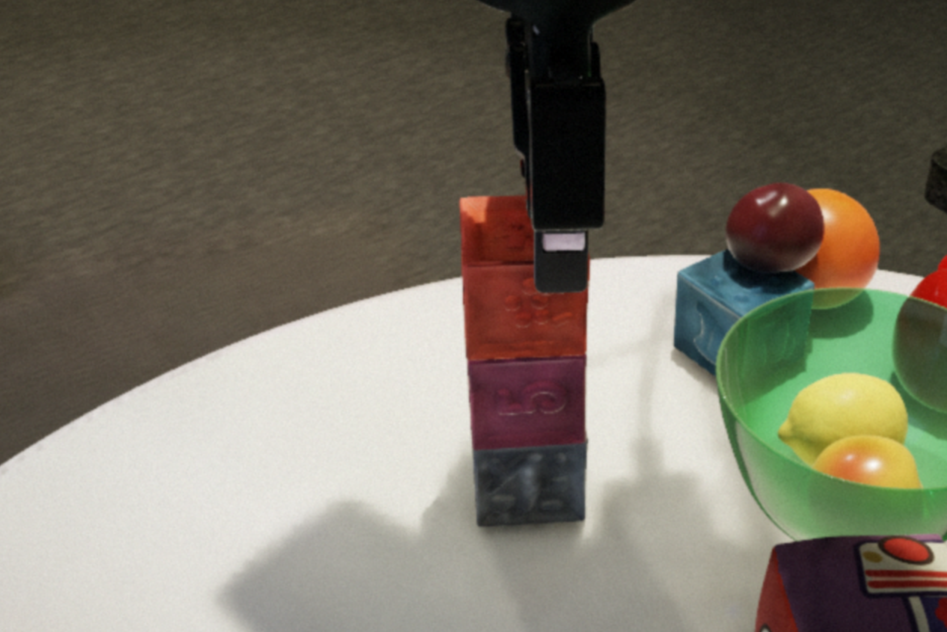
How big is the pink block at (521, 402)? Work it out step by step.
Real size ≈ 5.3 cm
Opposite edges: (469, 405), (586, 399)
Apparent size = √((586 - 469)² + (405 - 399)²) = 117 px
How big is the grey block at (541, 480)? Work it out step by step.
Real size ≈ 5.3 cm
Opposite edges: (475, 485), (586, 478)
Apparent size = √((586 - 475)² + (485 - 478)²) = 111 px
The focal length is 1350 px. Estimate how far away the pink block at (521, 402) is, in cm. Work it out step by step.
Depth = focal length × real size / apparent size = 1350 × 5.3 / 117 = 61.2 cm
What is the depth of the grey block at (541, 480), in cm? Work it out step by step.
Depth = focal length × real size / apparent size = 1350 × 5.3 / 111 = 64.5 cm
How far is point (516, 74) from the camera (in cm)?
52.4
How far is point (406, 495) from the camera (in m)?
0.683
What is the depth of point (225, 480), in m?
0.685
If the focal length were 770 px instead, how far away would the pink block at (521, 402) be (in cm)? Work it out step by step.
Depth = focal length × real size / apparent size = 770 × 5.3 / 117 = 34.9 cm
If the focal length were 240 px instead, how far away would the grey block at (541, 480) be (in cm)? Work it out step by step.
Depth = focal length × real size / apparent size = 240 × 5.3 / 111 = 11.5 cm
